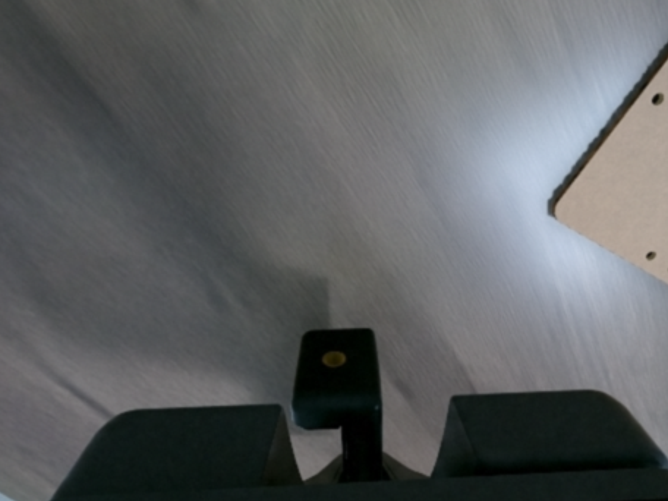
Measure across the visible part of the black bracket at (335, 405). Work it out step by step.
Actual size ~ 2.4 cm
Endpoints: (290, 405), (382, 405)
Size in the image = 382 - 290 = 92 px
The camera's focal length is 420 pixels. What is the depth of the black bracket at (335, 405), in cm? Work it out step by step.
Distance from the camera = focal length * actual size / size in the image = 420 * 2.4 / 92 = 11.0 cm
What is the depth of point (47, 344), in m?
0.161
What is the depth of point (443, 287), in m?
0.160
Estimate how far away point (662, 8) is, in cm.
12.0
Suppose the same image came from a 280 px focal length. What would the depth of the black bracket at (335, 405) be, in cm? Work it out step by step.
Distance from the camera = focal length * actual size / size in the image = 280 * 2.4 / 92 = 7.3 cm
